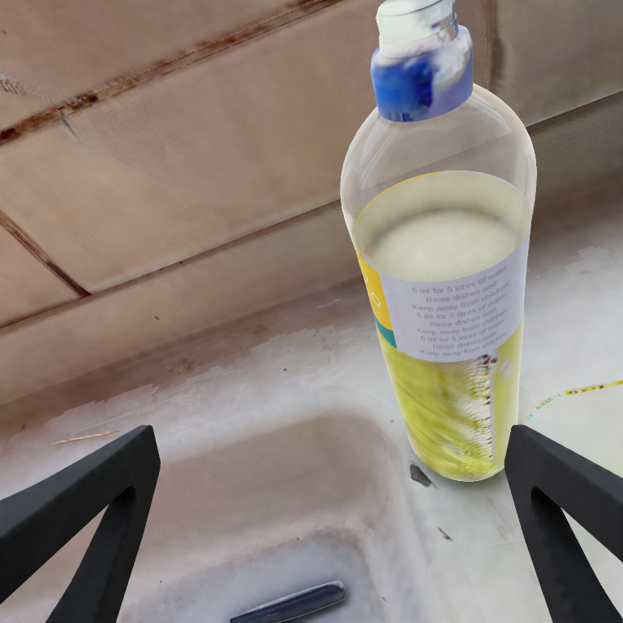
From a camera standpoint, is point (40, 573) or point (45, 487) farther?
point (40, 573)

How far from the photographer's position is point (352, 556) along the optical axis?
1.092 ft

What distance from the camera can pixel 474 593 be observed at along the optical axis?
0.218 metres

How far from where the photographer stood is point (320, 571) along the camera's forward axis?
33.3 cm

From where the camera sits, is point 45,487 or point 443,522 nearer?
point 45,487

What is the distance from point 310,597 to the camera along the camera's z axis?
1.035 feet

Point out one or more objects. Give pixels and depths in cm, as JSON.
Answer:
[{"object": "fork", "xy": [314, 602], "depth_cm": 31.3}, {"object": "yellow dish soap bottle", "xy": [472, 227], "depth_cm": 12.2}]

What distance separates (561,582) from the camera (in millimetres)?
89

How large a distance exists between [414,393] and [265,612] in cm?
23.1

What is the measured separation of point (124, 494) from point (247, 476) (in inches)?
10.33

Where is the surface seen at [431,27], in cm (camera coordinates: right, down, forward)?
(2.8, -6.7, 10.6)

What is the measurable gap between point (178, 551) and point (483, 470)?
0.886 ft

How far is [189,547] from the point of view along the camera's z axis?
0.370 m

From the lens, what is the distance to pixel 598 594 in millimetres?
87

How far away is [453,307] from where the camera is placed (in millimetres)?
145

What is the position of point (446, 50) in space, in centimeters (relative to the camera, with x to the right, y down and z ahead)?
(3.3, -6.4, 10.8)

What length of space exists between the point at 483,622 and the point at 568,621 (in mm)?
154

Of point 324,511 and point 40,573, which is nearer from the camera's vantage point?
point 324,511
